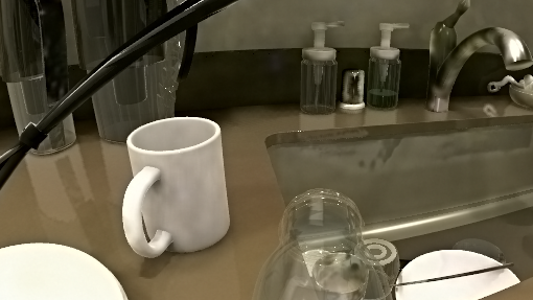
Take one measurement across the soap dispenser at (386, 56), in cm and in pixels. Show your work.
Real size ~ 16.1 cm
Edge pixels: (379, 107), (391, 24)
Size in pixels = sqrt((391 - 379)**2 + (107 - 24)**2) = 84 px
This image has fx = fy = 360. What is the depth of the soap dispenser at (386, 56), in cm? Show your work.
Distance from the camera = focal length * real size / size in pixels = 360 * 16.1 / 84 = 69.0 cm
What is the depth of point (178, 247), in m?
0.278
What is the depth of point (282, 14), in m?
0.639
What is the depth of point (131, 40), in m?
0.084
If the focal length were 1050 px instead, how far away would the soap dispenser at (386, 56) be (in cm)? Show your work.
Distance from the camera = focal length * real size / size in pixels = 1050 * 16.1 / 84 = 201.2 cm
